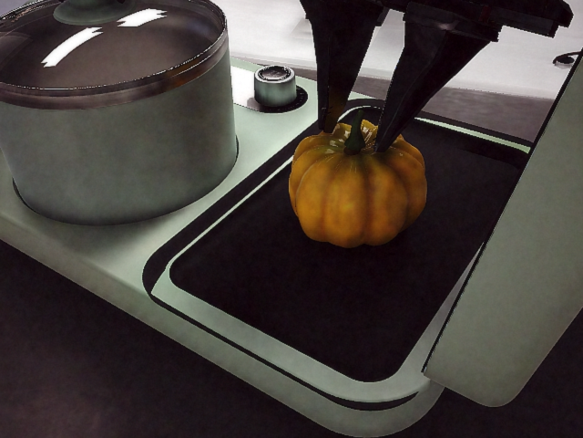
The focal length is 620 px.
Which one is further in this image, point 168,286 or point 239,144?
point 239,144

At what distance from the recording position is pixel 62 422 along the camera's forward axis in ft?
1.12

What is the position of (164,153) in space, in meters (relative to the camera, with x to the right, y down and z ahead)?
(-0.075, -0.038, 0.366)

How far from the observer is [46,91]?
1.070ft

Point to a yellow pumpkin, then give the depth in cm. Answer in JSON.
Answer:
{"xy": [342, 169], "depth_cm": 34.3}

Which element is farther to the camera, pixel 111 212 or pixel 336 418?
pixel 111 212

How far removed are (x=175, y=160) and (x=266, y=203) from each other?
69 millimetres

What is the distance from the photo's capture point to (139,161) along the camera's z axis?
1.184ft

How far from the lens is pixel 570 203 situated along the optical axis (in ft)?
0.53

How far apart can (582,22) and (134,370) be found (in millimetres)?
640

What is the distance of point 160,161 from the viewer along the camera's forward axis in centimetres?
36.8

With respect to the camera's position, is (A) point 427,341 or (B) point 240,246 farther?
(B) point 240,246

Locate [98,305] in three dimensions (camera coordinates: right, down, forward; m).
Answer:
(-0.126, 0.056, 0.408)

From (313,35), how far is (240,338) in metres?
0.17

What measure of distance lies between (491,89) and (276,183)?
0.31 meters

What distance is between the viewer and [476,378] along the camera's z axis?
0.22 metres

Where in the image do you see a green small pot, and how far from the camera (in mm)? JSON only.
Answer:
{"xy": [107, 146], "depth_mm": 349}

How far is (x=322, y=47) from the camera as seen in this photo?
346 mm

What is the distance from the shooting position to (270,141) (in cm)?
45.1
